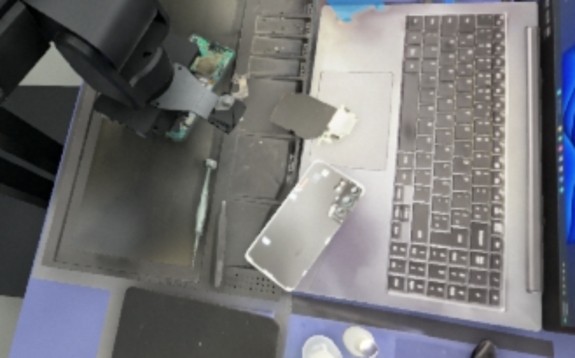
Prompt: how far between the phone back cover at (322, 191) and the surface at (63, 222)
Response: 31.6 centimetres.

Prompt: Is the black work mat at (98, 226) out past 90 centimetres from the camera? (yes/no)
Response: No.

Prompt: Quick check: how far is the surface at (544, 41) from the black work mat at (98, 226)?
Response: 54.4 centimetres.

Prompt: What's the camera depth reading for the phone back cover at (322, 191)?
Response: 44.6 centimetres.

